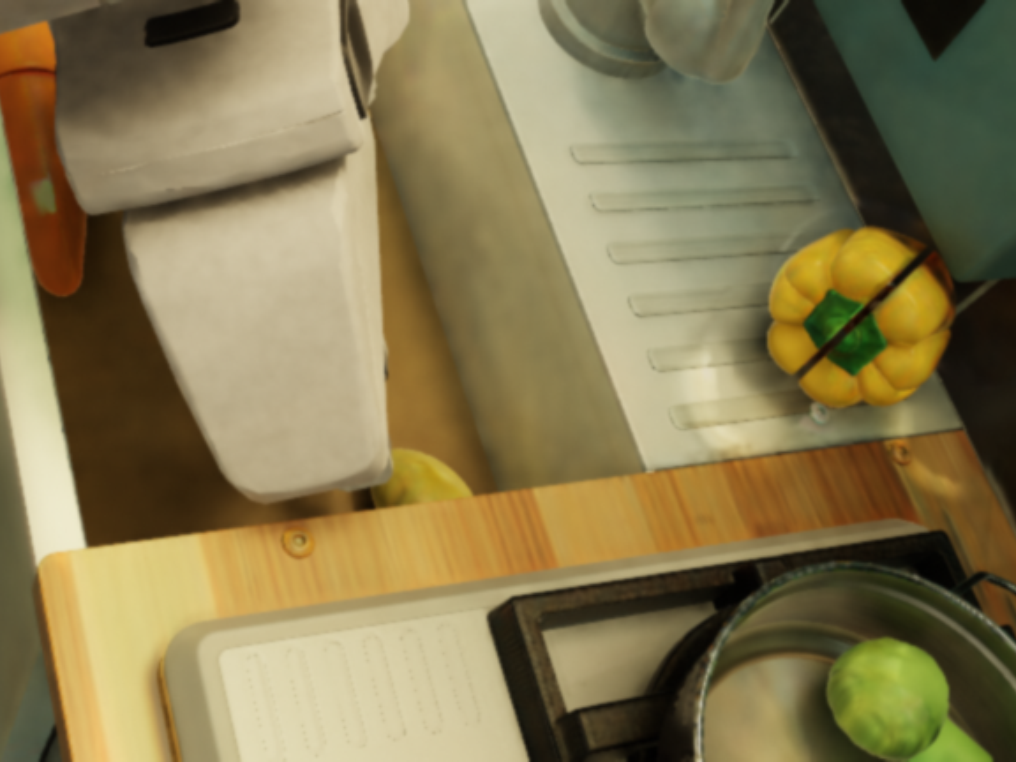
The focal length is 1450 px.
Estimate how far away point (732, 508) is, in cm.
39.7
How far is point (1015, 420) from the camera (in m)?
0.42
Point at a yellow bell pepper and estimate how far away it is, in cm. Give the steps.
Pixel: (875, 341)
Endpoints: (831, 407), (952, 285)
Size in the image = √((952 - 831)² + (407 - 285)²) = 172 px
Real size ≈ 4.8 cm
Distance from the camera = focal length × real size / size in the image = 1450 × 4.8 / 172 = 40.5 cm
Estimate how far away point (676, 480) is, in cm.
39.5
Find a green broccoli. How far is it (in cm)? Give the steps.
Pixel: (875, 713)
Endpoints: (855, 742), (948, 688)
Size in the image = √((948 - 855)² + (742 - 688)²) = 108 px
Real size ≈ 2.4 cm
Distance from the camera = focal length × real size / size in the image = 1450 × 2.4 / 108 = 32.2 cm
